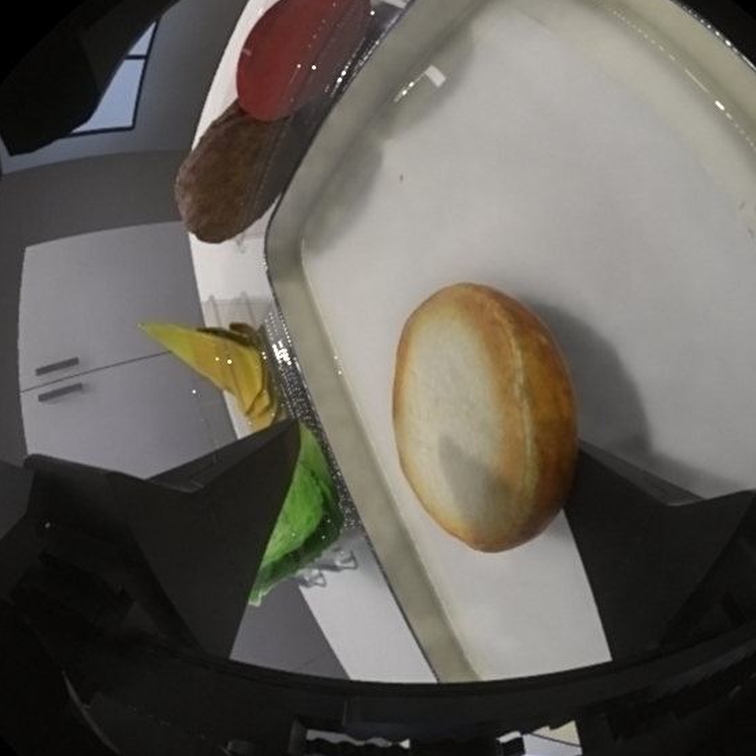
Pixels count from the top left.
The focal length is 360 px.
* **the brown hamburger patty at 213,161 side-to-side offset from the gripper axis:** 0.11 metres left
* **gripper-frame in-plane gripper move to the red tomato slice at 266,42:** 0.06 metres left, then 0.16 metres up
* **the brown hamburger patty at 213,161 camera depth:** 0.13 metres
